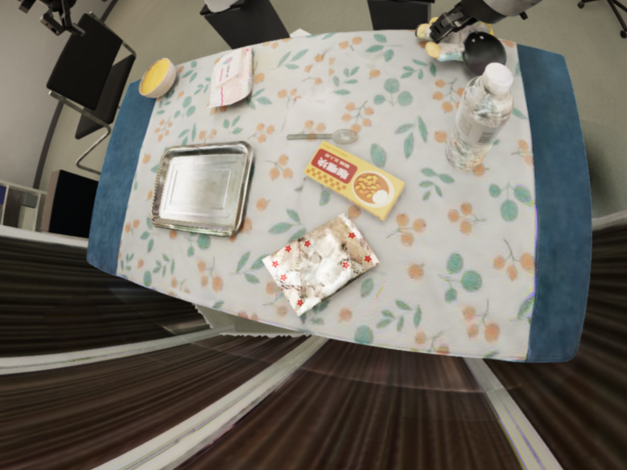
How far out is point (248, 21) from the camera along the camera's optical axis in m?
0.664

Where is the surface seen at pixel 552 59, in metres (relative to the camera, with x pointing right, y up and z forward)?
(0.487, 0.353, 0.360)

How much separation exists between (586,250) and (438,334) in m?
0.298

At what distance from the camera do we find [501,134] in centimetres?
38.9

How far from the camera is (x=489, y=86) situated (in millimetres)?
215

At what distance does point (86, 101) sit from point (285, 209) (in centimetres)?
122.5

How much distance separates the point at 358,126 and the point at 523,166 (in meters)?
0.290

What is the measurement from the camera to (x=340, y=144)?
47.1cm

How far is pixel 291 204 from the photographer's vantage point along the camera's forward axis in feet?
1.589

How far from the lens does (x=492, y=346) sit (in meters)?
0.357

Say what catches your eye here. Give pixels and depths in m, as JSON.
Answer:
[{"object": "yellow snack package", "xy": [350, 175], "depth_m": 0.435}, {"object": "clear water bottle", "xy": [470, 131], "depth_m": 0.286}, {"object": "spoon", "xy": [337, 138], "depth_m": 0.471}, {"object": "snack bag", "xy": [327, 273], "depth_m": 0.419}, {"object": "bowl", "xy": [159, 74], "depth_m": 0.596}, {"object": "silver metal tray", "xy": [196, 193], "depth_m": 0.546}]

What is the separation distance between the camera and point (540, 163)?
0.364 meters

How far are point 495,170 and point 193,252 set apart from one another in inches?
22.22

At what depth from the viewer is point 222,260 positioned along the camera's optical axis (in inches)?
20.15

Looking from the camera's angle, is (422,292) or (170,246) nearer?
(422,292)

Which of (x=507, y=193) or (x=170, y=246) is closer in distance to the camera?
(x=507, y=193)

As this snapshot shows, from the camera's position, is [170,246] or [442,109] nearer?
[442,109]

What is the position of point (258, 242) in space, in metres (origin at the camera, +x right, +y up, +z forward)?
(-0.095, -0.013, 0.494)
